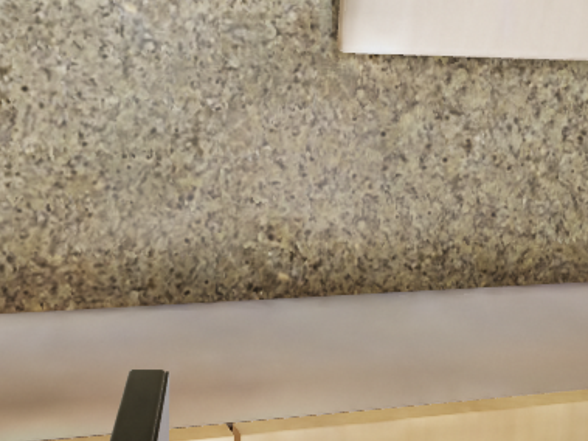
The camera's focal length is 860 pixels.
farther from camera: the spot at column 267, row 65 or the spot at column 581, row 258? spot at column 581, row 258
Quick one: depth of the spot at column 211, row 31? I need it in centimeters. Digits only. 76.4
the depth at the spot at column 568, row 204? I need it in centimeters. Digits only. 91.0
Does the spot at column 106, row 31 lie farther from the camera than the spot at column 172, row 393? Yes
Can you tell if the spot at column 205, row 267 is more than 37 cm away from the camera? Yes
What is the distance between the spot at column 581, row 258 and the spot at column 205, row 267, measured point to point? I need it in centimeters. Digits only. 40.4
